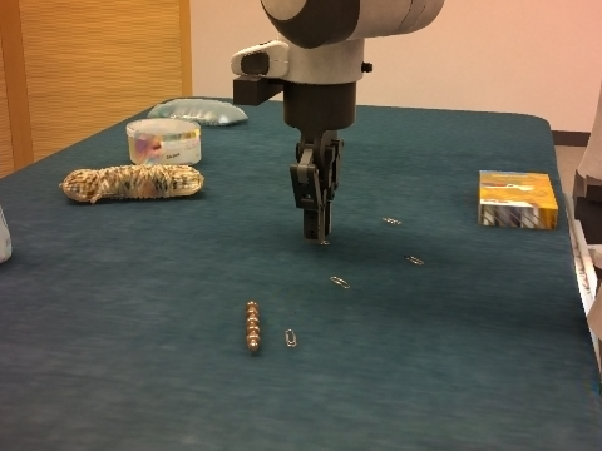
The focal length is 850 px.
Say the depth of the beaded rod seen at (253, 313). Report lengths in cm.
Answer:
I'd estimate 73.0 cm.
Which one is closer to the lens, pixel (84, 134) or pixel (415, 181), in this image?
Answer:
Pixel (415, 181), I think.
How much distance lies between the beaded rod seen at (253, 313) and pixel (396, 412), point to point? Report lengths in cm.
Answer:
Around 18.0 cm.
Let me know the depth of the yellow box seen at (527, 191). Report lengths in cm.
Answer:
Somewhere near 102.8 cm.
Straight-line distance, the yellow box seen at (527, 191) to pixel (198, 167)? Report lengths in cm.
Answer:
I get 46.4 cm.
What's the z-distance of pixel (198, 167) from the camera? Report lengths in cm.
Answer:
It's 121.4 cm away.
